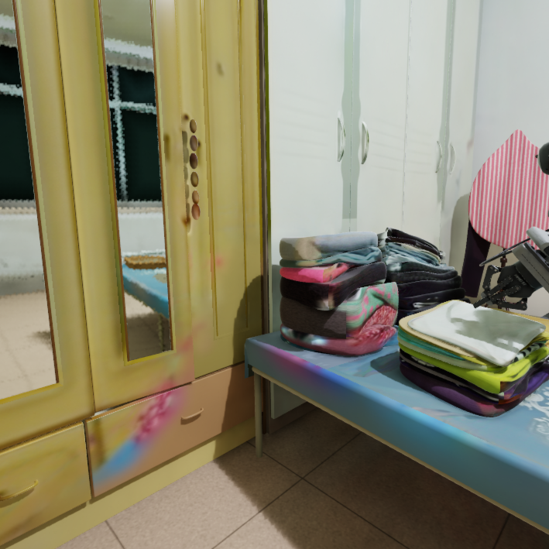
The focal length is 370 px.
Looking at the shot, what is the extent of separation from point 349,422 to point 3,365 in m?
0.804

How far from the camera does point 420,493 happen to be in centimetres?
111.8

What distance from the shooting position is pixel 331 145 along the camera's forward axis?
56.81 inches

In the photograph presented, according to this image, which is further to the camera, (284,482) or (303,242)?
(284,482)

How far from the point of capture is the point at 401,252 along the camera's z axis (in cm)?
132.7

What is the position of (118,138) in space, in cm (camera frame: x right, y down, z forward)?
(-39.2, -34.4, 93.0)

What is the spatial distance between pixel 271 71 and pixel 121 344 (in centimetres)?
96.3

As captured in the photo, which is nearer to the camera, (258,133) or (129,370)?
(129,370)

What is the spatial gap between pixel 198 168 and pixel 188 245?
229 mm

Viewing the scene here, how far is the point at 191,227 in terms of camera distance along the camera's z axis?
1.099 m

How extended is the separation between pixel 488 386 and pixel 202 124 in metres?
0.987

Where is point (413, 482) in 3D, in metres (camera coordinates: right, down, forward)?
(0.435, 0.652, 1.162)

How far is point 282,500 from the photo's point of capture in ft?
3.618

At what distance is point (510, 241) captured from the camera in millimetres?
2143

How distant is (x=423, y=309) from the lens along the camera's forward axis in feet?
4.166

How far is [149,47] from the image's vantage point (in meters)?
0.945

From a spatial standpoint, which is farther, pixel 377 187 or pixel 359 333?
pixel 377 187
